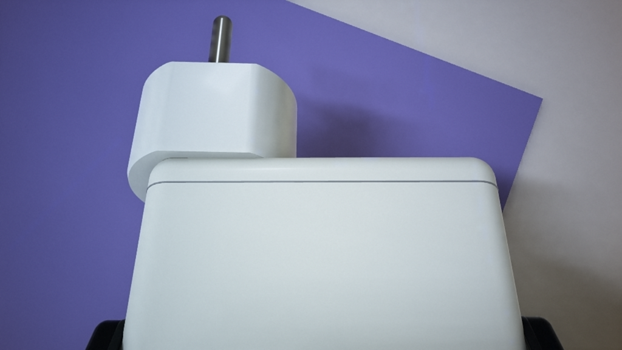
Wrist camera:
The distance from the camera to the surface at (526, 126) comes out to 200 millimeters.
Relative to the camera, the surface at (83, 138) sits at a depth of 203 millimeters.
Comparing the surface at (185, 188) and the surface at (554, 217), the smaller distance from the camera belongs to the surface at (185, 188).
Straight-line distance, the surface at (406, 135) to the surface at (554, 217): 57 millimeters.
The surface at (50, 141) lies at roughly 203 millimeters from the camera.
The depth of the surface at (85, 207) is 196 millimeters.
